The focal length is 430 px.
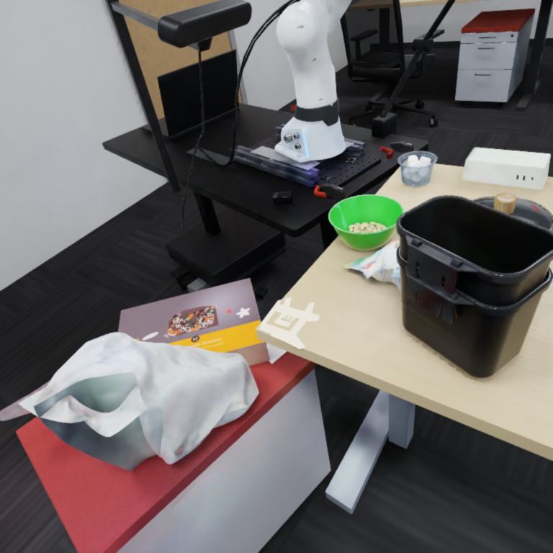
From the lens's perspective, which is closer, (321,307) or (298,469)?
(321,307)

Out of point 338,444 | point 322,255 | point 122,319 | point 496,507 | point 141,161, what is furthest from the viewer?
point 141,161

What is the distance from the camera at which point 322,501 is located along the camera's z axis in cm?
129.9

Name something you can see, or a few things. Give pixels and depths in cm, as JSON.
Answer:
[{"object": "white box", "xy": [525, 166], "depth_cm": 99.7}, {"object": "clear cup", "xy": [418, 180], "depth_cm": 109.5}, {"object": "white plastic bag", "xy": [160, 402], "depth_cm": 68.7}, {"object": "green bowl", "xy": [350, 209], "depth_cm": 99.4}]

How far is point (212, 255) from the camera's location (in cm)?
204.8

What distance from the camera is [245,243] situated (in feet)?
6.84

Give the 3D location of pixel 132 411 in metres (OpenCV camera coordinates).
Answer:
(-0.221, 0.208, 0.666)

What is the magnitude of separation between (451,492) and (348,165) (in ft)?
3.29

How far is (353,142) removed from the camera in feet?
4.31

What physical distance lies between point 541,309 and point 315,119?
0.73 m

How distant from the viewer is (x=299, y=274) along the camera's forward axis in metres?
2.15

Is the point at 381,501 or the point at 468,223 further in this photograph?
the point at 381,501

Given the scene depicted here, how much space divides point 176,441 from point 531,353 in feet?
1.96

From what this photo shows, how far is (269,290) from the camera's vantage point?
6.882 ft

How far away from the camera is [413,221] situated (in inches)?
25.57

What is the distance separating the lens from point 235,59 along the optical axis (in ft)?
5.64

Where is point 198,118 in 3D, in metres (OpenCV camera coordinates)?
(-0.318, -0.642, 1.760)

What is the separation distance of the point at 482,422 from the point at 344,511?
82.8 cm
